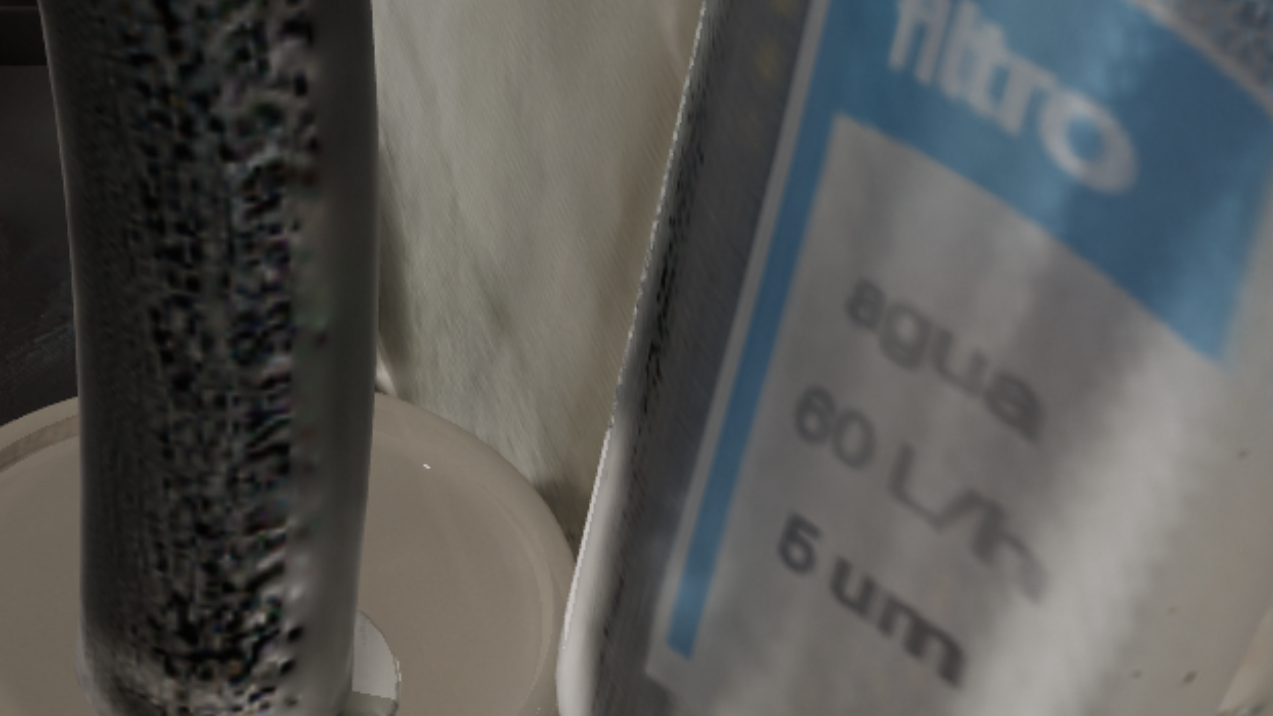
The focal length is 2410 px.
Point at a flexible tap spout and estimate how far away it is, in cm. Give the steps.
Pixel: (193, 238)
Opposite edges: (75, 337), (378, 315)
Span in pixels = sqrt((378 - 75)**2 + (337 - 315)**2) = 304 px
Real span ~ 2.0 cm
Depth = focal length * real span / span in pixels = 2410 * 2.0 / 304 = 15.9 cm
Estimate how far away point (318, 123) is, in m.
0.148
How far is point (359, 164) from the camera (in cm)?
15.3
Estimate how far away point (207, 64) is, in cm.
14.2
